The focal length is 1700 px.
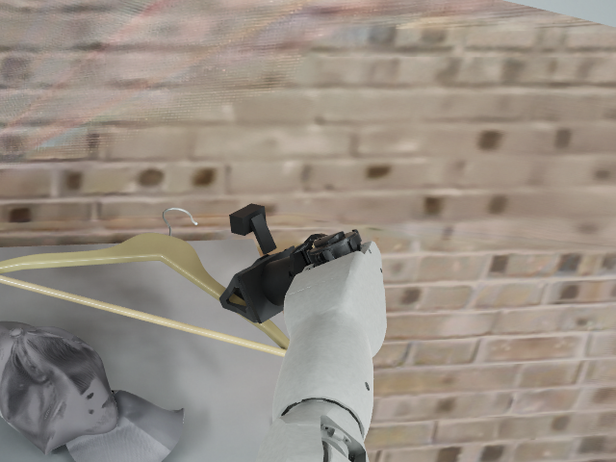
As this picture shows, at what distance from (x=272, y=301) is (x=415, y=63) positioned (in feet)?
1.674

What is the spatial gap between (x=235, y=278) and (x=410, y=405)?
2.651 ft

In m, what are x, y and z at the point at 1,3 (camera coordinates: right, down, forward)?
(-0.401, -0.298, 2.221)

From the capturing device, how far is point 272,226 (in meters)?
2.554

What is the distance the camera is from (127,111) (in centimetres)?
236.9

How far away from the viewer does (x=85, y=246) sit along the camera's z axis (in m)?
2.384

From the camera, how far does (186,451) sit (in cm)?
207.8

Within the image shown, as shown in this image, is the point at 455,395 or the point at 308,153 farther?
the point at 455,395

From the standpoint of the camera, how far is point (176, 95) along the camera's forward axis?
7.790 ft

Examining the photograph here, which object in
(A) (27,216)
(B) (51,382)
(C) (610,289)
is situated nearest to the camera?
(B) (51,382)

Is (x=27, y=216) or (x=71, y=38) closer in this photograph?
(x=71, y=38)

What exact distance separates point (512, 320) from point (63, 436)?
3.313ft

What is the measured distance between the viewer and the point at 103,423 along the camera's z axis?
201.3 centimetres

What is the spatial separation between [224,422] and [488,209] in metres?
0.694

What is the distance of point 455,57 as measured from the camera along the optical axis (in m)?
2.457

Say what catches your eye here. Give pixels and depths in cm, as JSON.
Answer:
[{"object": "grey cloth cap", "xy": [48, 397], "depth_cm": 202.0}, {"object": "empty light wooden hanger", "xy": [140, 248], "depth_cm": 223.5}]

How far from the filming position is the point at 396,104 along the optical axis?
2479mm

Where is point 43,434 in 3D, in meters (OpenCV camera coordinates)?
(-0.312, 0.240, 2.005)
